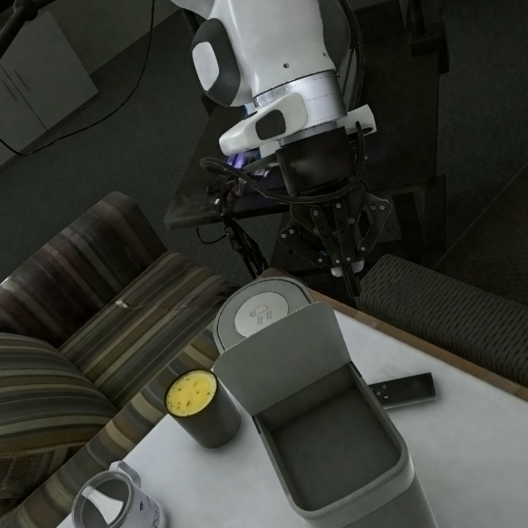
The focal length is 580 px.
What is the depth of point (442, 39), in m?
1.326
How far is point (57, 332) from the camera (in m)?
1.629
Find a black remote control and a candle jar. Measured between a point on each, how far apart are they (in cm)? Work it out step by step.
Black remote control: pixel (398, 390), depth ≈ 83.5 cm
Candle jar: pixel (181, 397), depth ≈ 86.2 cm
Gap in the image plane ≈ 31.7 cm
Depth gap = 86.2 − 83.5 = 2.7 cm
Total distance = √(gap in the image plane² + depth gap²) = √(31.7² + 2.7²) = 31.8 cm
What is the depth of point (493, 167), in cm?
212.3
